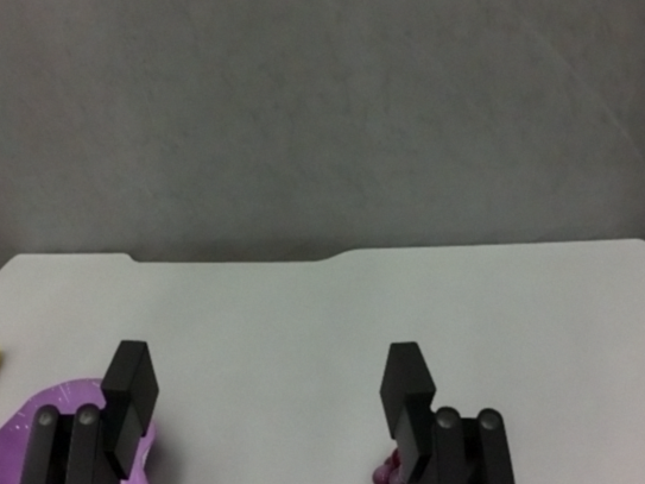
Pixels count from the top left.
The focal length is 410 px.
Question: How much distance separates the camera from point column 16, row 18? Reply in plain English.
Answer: About 42.6 centimetres.

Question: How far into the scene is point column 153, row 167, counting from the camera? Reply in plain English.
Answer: Somewhere near 54.3 centimetres.

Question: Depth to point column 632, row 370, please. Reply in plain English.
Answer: Looks like 29.8 centimetres.

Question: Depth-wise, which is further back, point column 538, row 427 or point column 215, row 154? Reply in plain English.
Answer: Point column 215, row 154 is further.

